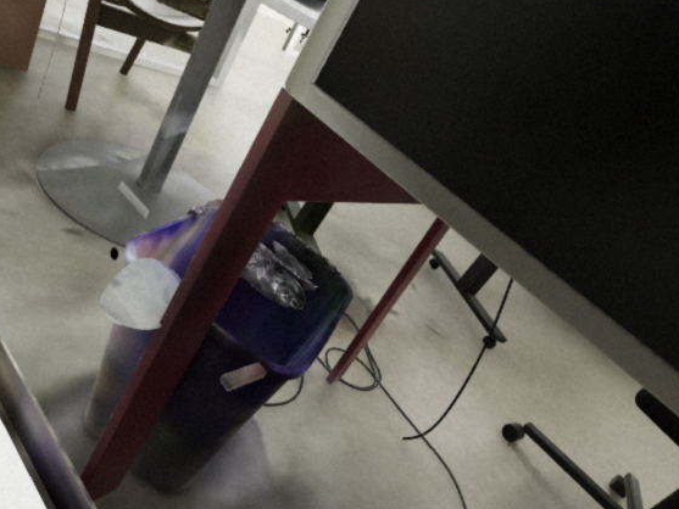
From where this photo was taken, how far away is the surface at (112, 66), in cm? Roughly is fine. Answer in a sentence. Measured from the camera, the surface at (112, 66) is 241 centimetres away.
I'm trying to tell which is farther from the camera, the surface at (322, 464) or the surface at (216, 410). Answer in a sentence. In this photo, of the surface at (322, 464) and the surface at (216, 410), the more distant one is the surface at (322, 464).
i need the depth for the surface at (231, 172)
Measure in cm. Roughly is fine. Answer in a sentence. From the lens, the surface at (231, 172) is about 215 centimetres away.
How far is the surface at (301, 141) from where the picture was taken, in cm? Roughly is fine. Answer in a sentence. Relative to the camera, the surface at (301, 141) sits at a depth of 55 centimetres.
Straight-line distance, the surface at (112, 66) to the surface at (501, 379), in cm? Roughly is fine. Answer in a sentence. The real-world distance between the surface at (112, 66) and the surface at (501, 379) is approximately 222 centimetres.
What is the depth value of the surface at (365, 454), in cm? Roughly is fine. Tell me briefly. The depth of the surface at (365, 454) is 123 centimetres.
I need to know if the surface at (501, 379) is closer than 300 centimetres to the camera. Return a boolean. True
